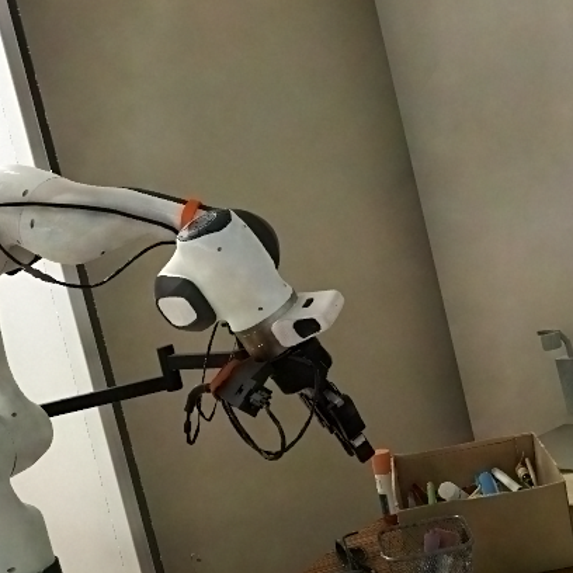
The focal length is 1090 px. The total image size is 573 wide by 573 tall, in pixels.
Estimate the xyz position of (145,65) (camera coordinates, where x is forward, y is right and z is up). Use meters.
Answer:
(2.754, -0.353, 0.554)

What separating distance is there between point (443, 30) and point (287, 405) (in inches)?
44.08

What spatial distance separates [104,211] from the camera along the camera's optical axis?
1.42 meters

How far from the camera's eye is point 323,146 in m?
3.06

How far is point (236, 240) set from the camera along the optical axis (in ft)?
4.11

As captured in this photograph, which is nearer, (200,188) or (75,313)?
(75,313)

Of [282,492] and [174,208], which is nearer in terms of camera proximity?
[174,208]

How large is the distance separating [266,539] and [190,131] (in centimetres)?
108.1

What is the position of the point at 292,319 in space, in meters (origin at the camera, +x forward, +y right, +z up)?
(1.264, 0.007, -0.038)

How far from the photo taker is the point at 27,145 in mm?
2565

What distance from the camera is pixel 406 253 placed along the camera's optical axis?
321.0cm

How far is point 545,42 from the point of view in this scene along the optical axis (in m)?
2.74

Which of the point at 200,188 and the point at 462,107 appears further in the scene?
the point at 462,107

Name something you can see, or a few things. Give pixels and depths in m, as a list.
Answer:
- black sunglasses (344, 559): 1.436 m

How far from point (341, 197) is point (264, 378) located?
1.85 metres

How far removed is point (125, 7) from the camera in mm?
2734

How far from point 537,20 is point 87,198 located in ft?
5.51

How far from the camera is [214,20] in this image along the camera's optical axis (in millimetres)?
2882
